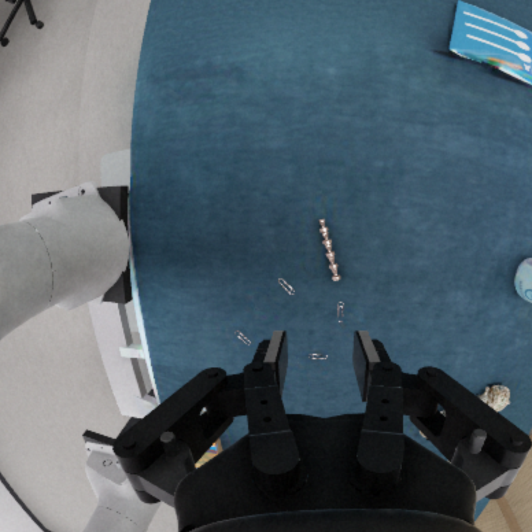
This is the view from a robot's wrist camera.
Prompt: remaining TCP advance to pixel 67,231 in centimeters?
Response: 13.4

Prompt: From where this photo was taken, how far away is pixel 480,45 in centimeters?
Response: 27.9

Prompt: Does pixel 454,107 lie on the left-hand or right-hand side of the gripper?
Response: right

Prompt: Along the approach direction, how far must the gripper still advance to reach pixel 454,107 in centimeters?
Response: 24.0

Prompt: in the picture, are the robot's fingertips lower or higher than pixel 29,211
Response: lower

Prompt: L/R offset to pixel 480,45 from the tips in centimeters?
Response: right by 22.0

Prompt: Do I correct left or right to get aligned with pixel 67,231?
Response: left

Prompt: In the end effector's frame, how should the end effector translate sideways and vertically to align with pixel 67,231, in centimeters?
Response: left by 28.7, then up by 6.6

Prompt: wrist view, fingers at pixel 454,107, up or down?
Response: up

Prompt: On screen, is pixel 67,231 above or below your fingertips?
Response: above

